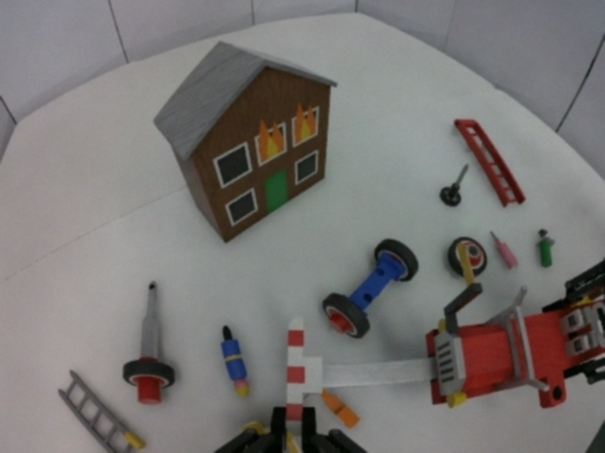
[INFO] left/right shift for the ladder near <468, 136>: Right 0.267 m
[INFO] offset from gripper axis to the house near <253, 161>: Left 0.041 m / up 0.181 m
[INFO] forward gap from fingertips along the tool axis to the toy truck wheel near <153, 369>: 0.051 m
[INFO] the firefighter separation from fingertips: 0.099 m
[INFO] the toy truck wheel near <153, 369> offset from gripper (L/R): Left 0.117 m
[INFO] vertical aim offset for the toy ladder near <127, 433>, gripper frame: Down 0.072 m
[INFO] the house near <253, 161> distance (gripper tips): 0.212 m
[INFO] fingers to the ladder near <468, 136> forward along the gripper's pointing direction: 0.230 m
